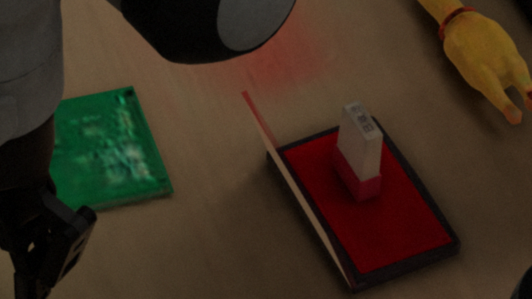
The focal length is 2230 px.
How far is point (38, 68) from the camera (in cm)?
118.7
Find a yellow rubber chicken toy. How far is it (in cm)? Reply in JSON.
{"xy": [490, 69], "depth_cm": 156.3}
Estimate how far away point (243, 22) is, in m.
1.133
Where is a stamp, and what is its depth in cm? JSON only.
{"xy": [360, 138], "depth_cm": 147.6}
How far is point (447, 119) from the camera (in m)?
1.575
